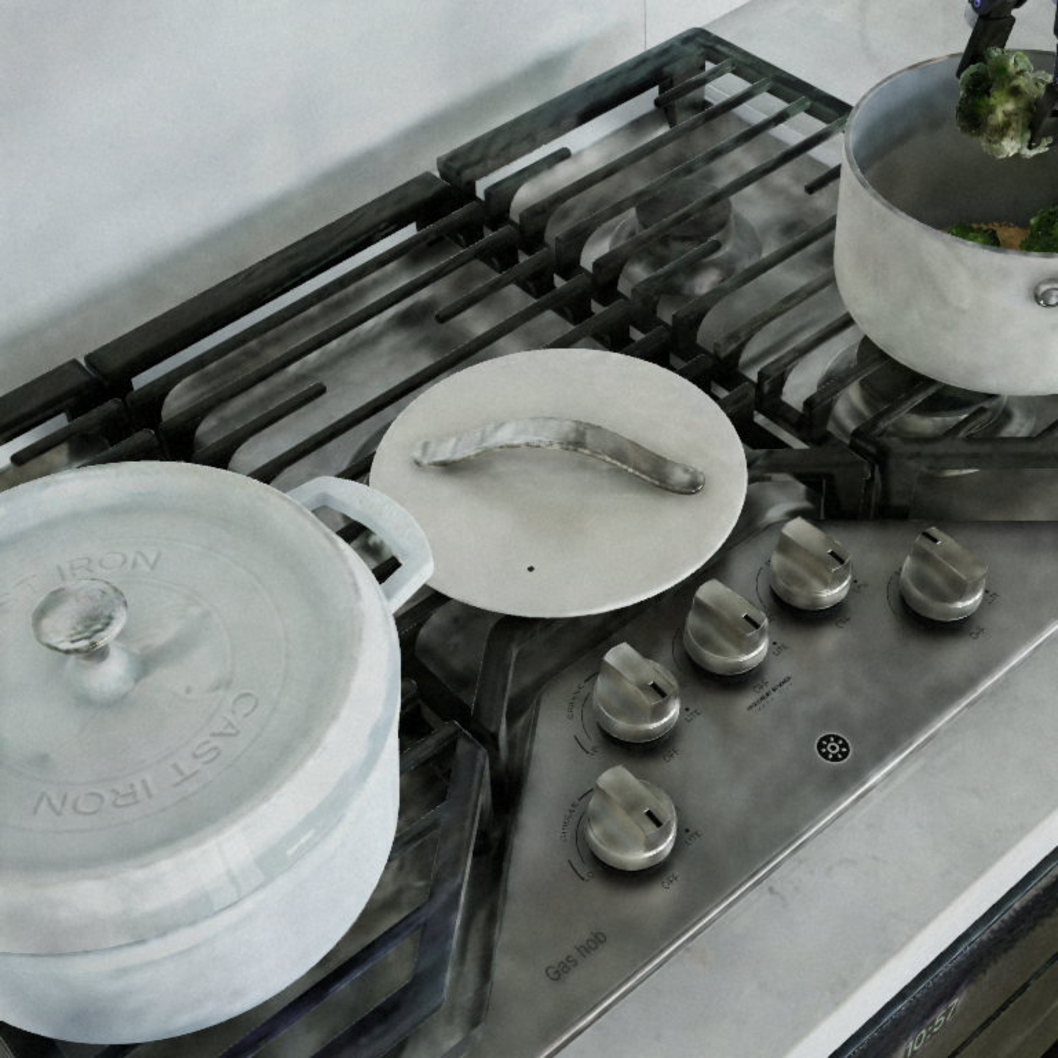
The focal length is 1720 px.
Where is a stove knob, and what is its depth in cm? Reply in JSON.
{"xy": [958, 588], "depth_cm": 87.3}
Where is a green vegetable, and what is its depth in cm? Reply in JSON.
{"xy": [1004, 76], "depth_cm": 87.6}
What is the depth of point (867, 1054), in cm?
85.8
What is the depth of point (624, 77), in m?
1.202
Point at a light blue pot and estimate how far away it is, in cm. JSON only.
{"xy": [98, 1002], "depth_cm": 66.6}
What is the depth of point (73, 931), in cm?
62.4
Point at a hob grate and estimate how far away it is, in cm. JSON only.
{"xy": [438, 927], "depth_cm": 74.8}
